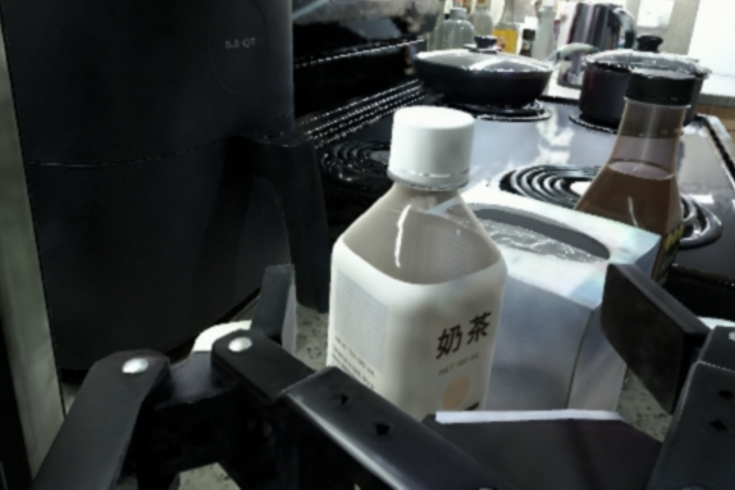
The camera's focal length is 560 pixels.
Tool frame: point [566, 274]'s up/down offset from the tool axis?

down 4.8 cm

4 cm forward along the gripper axis — would that still leave it short of point [566, 274]?

yes

How much farther forward along the tool axis is point [212, 258] than the fingertips?

approx. 21.3 cm

Point [566, 274], left or right of the fingertips, and how much?

right 8.1 cm

To center the gripper on point [212, 258], go left or right?

left

